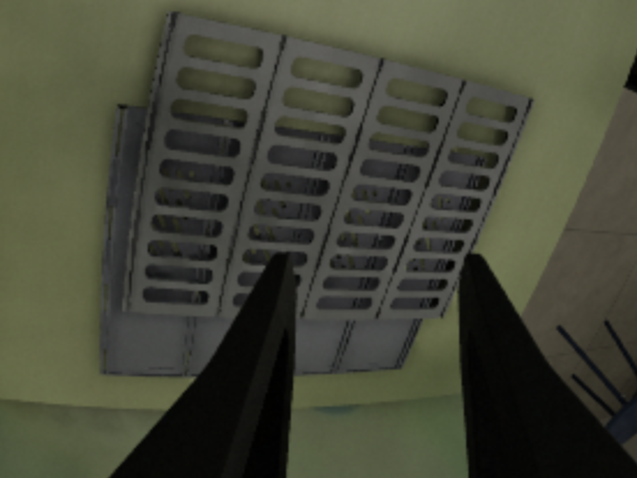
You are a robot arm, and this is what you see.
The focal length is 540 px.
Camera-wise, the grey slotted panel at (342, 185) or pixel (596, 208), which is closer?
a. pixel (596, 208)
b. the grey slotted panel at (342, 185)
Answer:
b
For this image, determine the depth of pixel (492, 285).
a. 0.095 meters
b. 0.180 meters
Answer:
a
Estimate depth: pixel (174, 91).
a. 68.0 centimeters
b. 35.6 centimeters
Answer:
b
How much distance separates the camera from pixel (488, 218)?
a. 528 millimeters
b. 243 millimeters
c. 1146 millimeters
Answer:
a
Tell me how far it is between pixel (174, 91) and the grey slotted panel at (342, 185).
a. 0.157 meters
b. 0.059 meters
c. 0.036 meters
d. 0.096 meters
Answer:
a
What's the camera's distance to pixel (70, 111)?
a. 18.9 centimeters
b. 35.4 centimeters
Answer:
b
